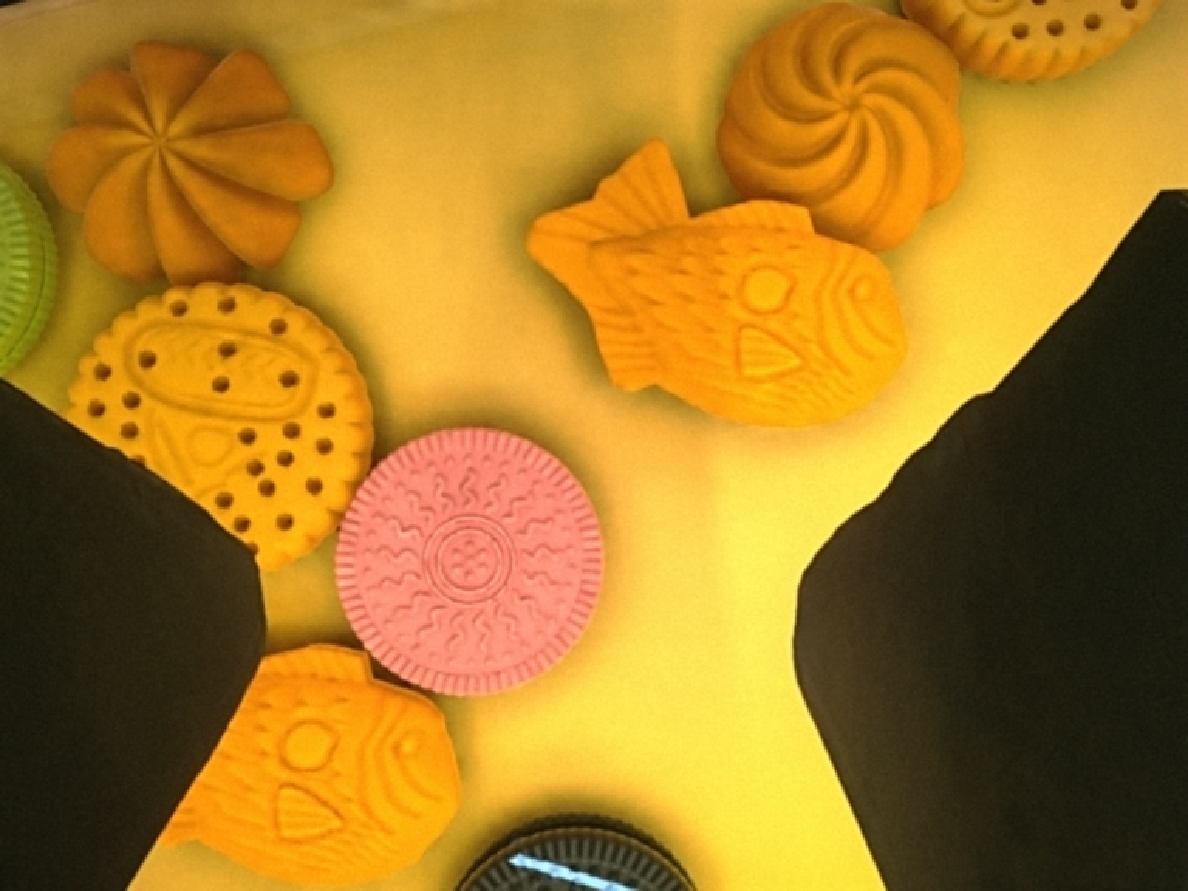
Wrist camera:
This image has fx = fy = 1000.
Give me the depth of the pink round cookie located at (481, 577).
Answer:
6.5 inches.
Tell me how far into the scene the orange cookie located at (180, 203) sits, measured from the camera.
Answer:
6.4 inches.
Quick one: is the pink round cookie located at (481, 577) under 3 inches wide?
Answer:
Yes.
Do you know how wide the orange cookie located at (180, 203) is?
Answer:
1.6 inches.
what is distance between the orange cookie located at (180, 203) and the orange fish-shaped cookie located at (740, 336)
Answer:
3.7 inches.
